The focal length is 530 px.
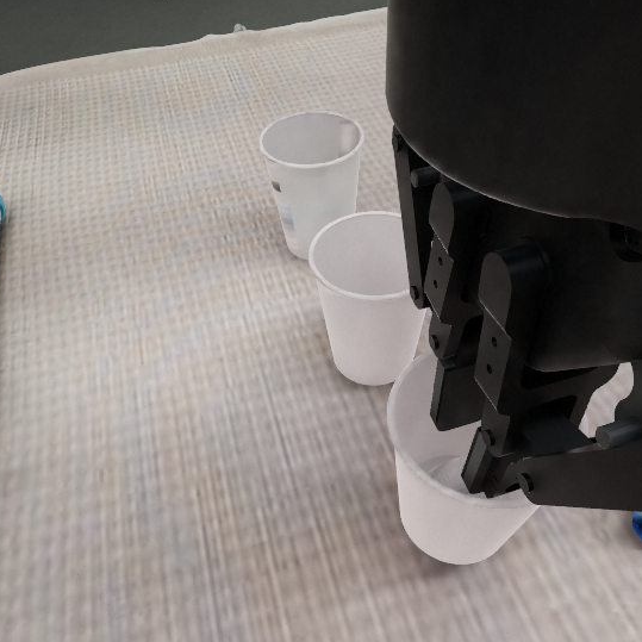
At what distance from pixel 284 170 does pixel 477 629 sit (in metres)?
0.274

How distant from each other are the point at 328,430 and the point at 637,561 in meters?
0.166

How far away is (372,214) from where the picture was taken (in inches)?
11.68

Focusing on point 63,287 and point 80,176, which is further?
point 80,176

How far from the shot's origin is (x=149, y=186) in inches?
18.98

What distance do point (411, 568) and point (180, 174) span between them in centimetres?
38.8

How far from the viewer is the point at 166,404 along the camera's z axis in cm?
32.0

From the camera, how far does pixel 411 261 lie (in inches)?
7.11

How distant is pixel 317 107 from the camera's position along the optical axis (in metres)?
0.560

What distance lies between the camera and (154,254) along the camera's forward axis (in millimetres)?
418

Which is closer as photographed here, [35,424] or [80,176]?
[35,424]

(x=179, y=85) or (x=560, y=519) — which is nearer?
(x=560, y=519)

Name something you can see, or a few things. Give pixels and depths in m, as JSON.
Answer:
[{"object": "white paper cup", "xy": [298, 144], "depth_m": 0.389}]

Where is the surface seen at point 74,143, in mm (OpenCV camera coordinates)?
(-237, -169, 541)

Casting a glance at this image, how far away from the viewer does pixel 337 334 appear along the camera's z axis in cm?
29.0

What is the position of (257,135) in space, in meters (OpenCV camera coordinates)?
(-0.060, -0.175, 0.530)

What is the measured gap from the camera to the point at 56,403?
1.069 ft
